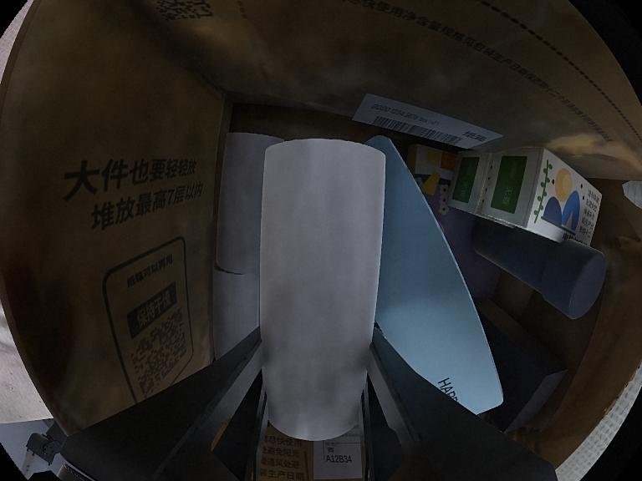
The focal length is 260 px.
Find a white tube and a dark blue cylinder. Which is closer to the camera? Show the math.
White tube: pixel (325, 358), depth ≈ 6.8 cm
Dark blue cylinder: pixel (557, 278), depth ≈ 10.4 cm
Depths: 6.8 < 10.4
Closer: white tube
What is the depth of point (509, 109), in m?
0.081
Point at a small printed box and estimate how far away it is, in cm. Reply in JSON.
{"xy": [548, 188], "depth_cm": 10.4}
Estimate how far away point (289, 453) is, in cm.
13.0
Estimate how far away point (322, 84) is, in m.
0.103
